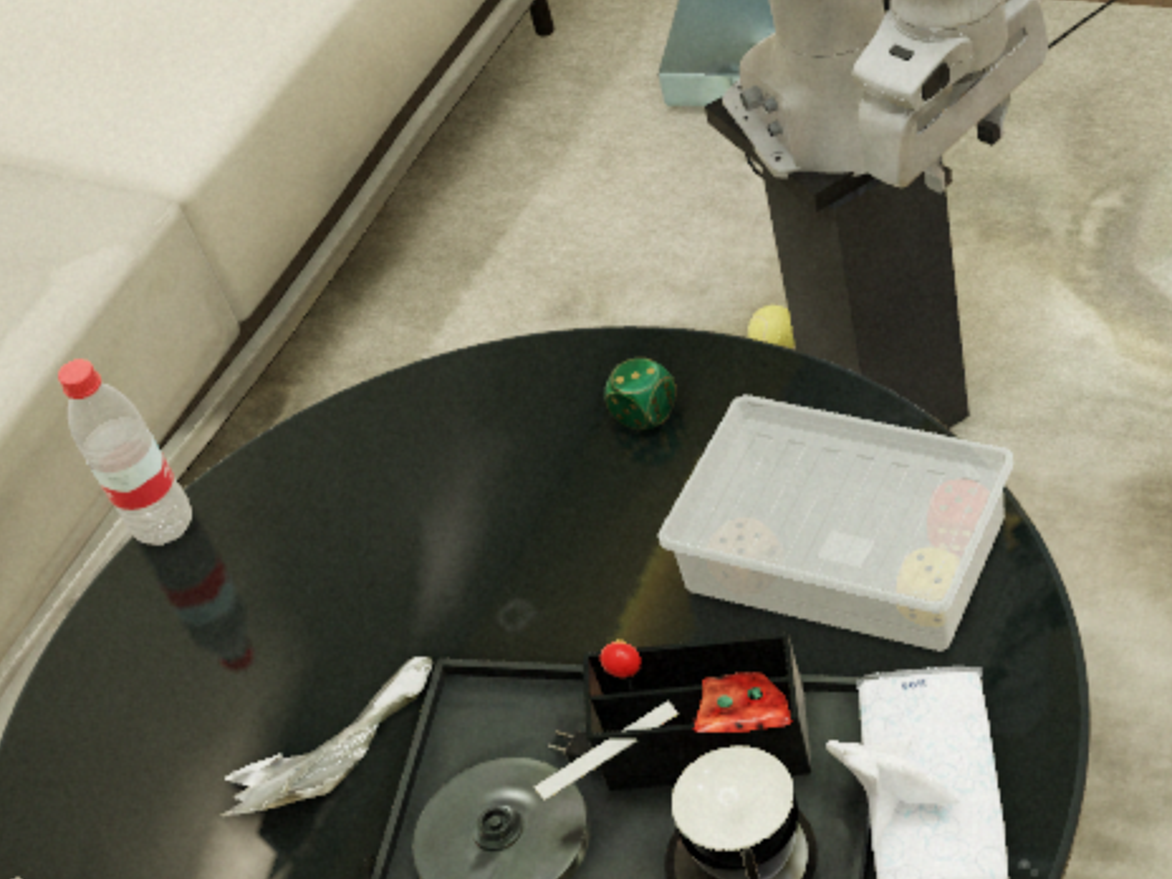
The estimated width of the black cup @ x=738, y=839 is 0.10m.
Of the black cup @ x=738, y=839 and the translucent box lid @ x=910, y=508, the lower depth value goes to the black cup.
The distance of the crumpled white wrapper @ x=334, y=764 from the translucent box lid @ x=910, y=508 is about 0.53m.
The camera depth at the green die @ x=630, y=392 is 1.89m.
The depth of the crumpled white wrapper is 1.72m.
The range from the camera to the white tissue pack is 1.58m.
